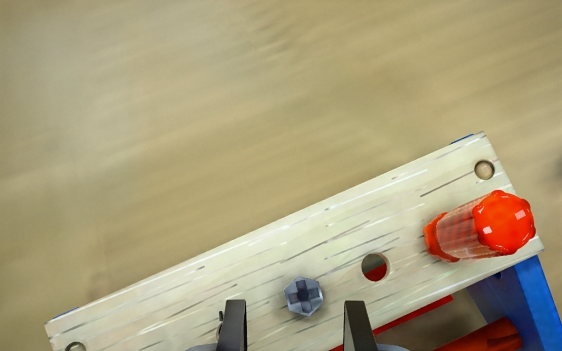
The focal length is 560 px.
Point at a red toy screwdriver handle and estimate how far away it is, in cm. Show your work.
Location: (500, 220)
Edge pixels: (472, 199), (484, 258)
Span in pixels = sqrt((484 - 472)^2 + (258 - 199)^2) = 60 px
Real span ≈ 2.5 cm
Depth = focal length * real span / span in pixels = 560 * 2.5 / 60 = 23.3 cm
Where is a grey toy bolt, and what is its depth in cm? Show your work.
Location: (304, 300)
Edge pixels: (289, 310), (318, 281)
Span in pixels = sqrt((318 - 289)^2 + (310 - 281)^2) = 41 px
Real span ≈ 2.0 cm
Depth = focal length * real span / span in pixels = 560 * 2.0 / 41 = 27.3 cm
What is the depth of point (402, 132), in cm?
42.6
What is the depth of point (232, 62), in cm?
43.5
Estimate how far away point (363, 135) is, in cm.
42.5
